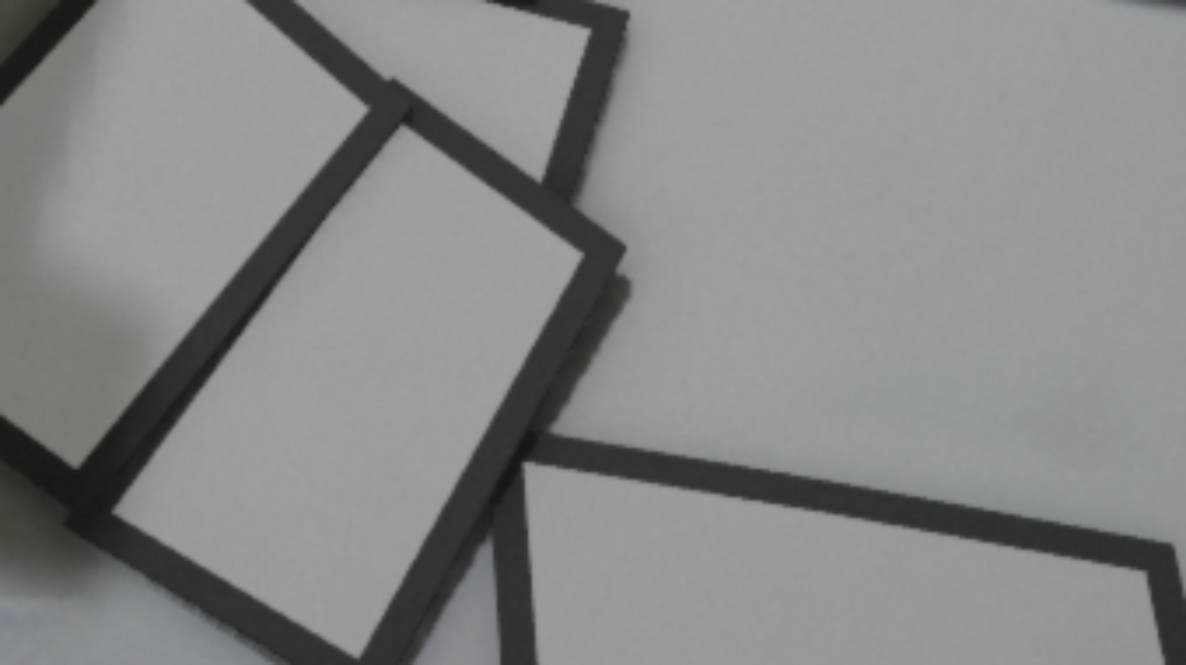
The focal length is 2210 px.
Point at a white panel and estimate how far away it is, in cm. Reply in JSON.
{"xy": [383, 488], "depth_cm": 46.4}
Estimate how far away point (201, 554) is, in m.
0.460
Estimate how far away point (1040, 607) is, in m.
0.459
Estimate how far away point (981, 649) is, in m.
0.455
